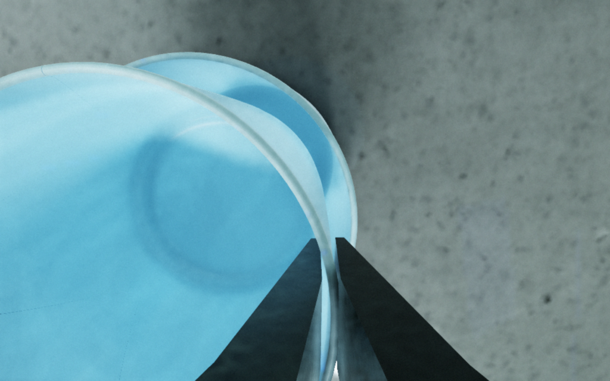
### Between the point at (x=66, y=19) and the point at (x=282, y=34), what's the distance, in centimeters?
Roughly 8.4 cm.

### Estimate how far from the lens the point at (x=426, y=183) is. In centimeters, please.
Roughly 21.2 cm.

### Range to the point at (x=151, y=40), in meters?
Roughly 0.212 m.

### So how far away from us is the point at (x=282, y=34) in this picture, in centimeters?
Roughly 20.6 cm.

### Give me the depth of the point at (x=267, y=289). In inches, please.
Roughly 6.6 in.

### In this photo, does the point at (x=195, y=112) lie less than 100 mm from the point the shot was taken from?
No.

